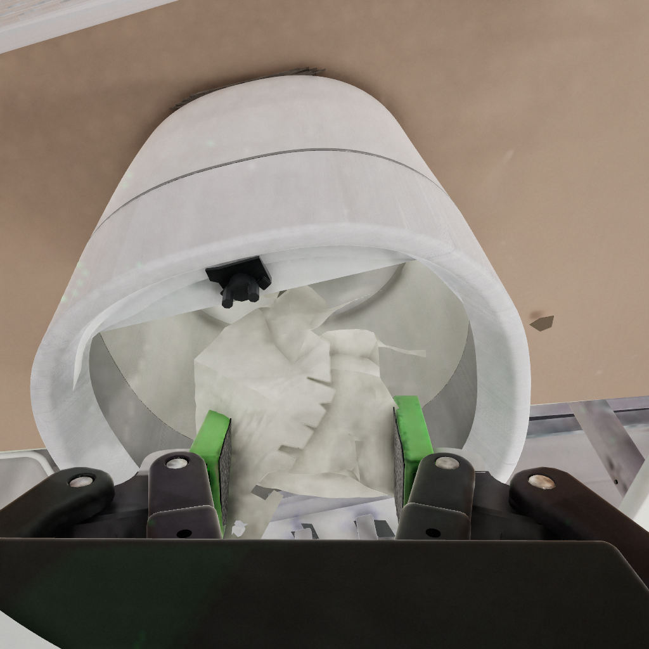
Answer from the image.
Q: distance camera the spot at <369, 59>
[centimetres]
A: 22.8 centimetres
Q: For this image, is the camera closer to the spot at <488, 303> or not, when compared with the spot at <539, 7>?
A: Yes
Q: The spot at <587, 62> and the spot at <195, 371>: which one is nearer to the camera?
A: The spot at <195, 371>
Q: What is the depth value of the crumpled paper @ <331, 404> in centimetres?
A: 14.9 centimetres
